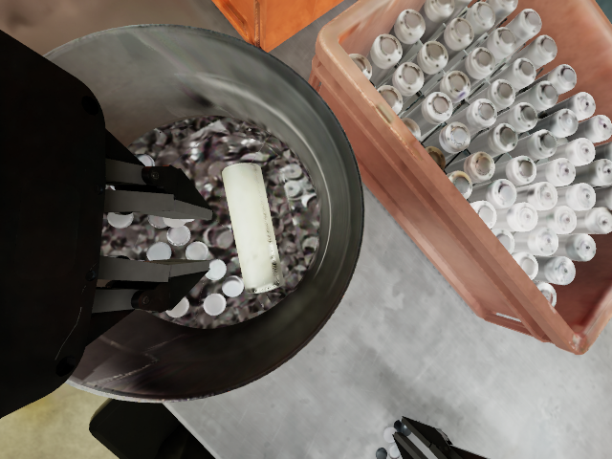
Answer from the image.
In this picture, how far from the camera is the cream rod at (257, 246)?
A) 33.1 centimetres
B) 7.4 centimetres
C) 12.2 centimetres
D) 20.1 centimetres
D

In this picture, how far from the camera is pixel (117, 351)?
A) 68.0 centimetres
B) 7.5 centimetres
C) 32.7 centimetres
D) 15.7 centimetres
D

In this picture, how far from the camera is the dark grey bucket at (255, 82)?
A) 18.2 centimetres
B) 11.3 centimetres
A

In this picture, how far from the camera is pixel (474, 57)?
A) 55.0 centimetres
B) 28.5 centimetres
B

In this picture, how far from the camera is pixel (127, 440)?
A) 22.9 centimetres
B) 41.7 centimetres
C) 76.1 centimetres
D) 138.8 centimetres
C

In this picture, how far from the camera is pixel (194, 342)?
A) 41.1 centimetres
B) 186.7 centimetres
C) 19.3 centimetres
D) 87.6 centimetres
C

